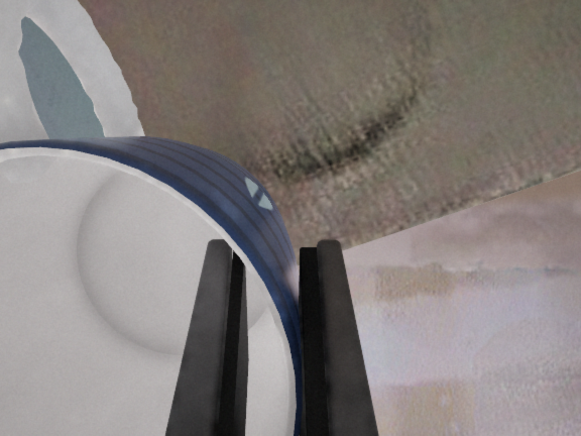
**What is the true 3D distance from the spot at <421, 194> to the spot at <574, 158>? Answer in a sentence.**
My estimate is 45mm.

**How far apart, point to point, are the spot at <332, 206> and the spot at <394, 90>? Answer in a sentence.**
It comes to 39mm.

**What distance is the spot at <332, 206> from the camera at? Tell me briefly.**
Maybe 225mm.

**Of the spot at <394, 90> and the spot at <163, 183>, which is a longer way from the camera? Answer in a sentence.**
The spot at <394, 90> lies farther out.

**How far is the spot at <421, 194> from me, looking through this camera? Answer in a sentence.**
The spot at <421, 194> sits about 222mm away.

**Camera-to-spot at <574, 158> range? Tell me briefly.**
Roughly 215mm.

